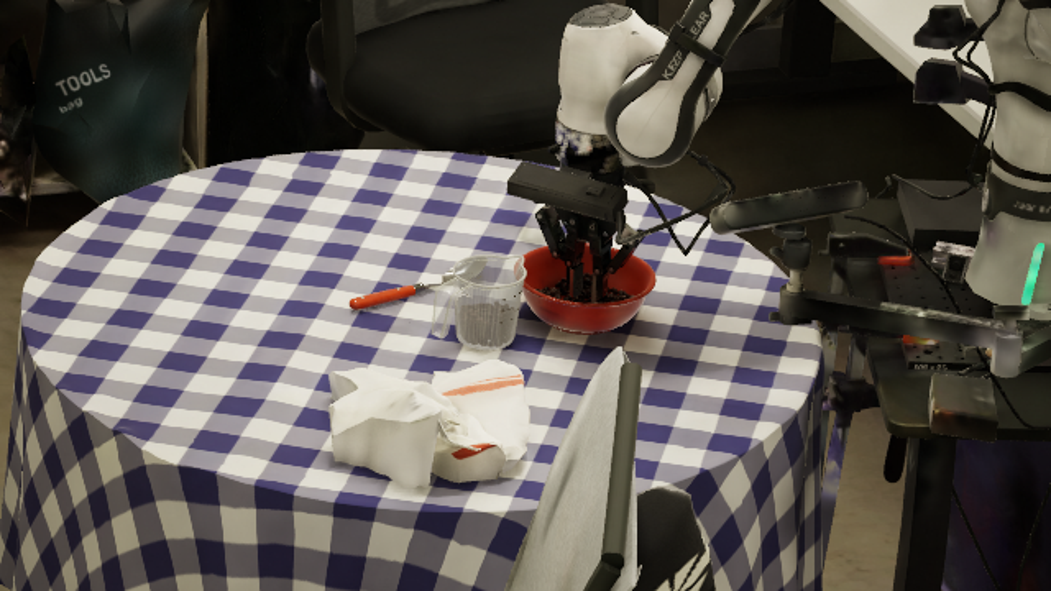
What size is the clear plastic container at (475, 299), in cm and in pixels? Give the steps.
Actual size ≈ 10.8 cm
Edges: (469, 346), (486, 254)
Apparent size = √((486 - 469)² + (346 - 254)²) = 94 px
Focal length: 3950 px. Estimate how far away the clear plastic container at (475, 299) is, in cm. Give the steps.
Distance = focal length × actual size / apparent size = 3950 × 10.8 / 94 = 453.8 cm
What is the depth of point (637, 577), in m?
3.310
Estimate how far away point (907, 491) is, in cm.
467.5
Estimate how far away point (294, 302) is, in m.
4.492
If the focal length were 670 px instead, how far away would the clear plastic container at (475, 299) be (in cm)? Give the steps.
Distance = focal length × actual size / apparent size = 670 × 10.8 / 94 = 77.0 cm
